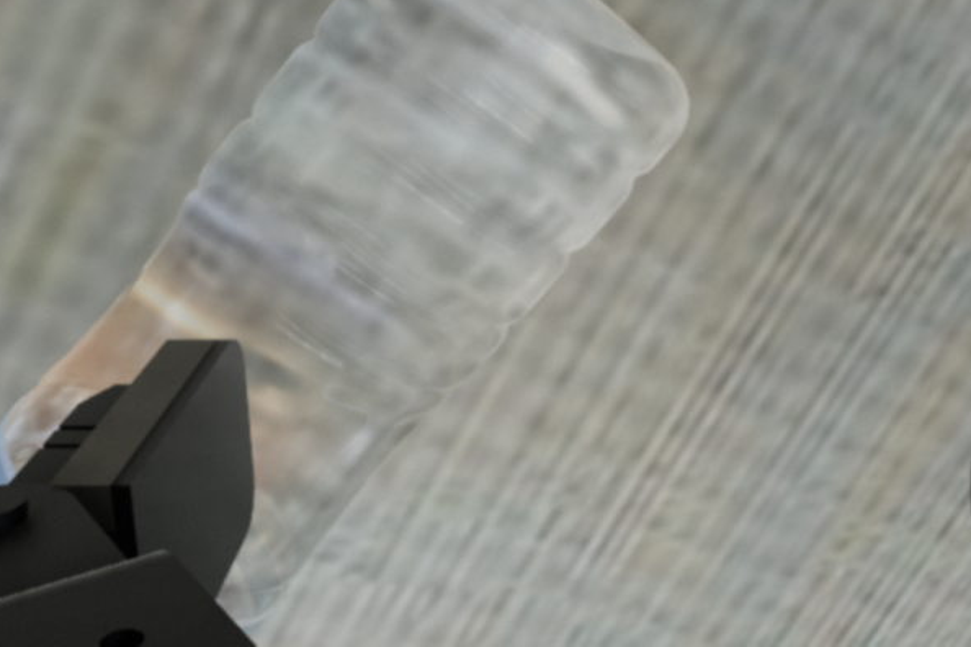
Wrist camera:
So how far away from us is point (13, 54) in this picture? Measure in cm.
23.7
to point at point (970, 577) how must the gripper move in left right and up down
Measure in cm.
right: 9.3, then down: 11.9
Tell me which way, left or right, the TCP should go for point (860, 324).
right
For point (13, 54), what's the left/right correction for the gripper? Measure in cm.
left: 9.9
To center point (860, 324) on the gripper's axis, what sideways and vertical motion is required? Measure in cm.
right: 5.7, then down: 4.4
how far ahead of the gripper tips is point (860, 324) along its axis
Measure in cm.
14.8
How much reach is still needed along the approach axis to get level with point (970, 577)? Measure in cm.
17.0
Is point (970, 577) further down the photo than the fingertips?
yes
